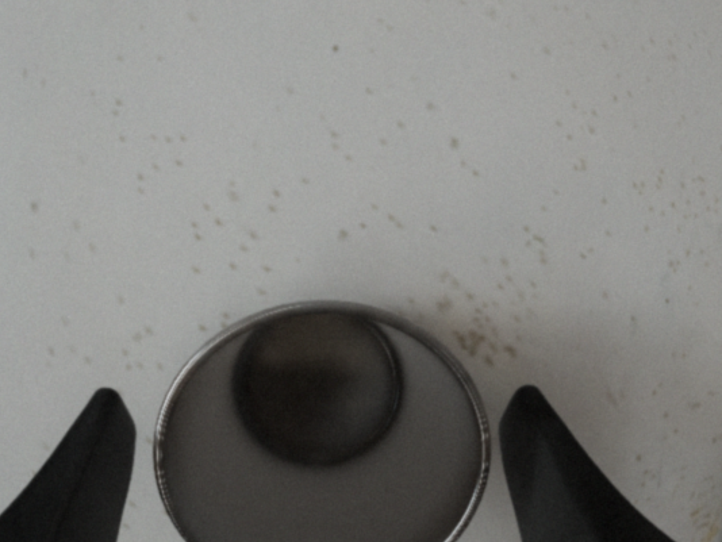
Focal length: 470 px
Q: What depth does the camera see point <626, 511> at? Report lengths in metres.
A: Estimated at 0.08 m.
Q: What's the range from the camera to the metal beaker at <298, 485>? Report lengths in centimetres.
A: Its depth is about 14 cm.
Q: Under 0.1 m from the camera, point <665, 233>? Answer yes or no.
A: No.
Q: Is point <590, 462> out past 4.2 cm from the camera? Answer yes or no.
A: Yes.
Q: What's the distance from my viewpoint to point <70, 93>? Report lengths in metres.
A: Approximately 0.16 m.
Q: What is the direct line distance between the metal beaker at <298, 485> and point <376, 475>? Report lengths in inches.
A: About 1 in, straight-line.
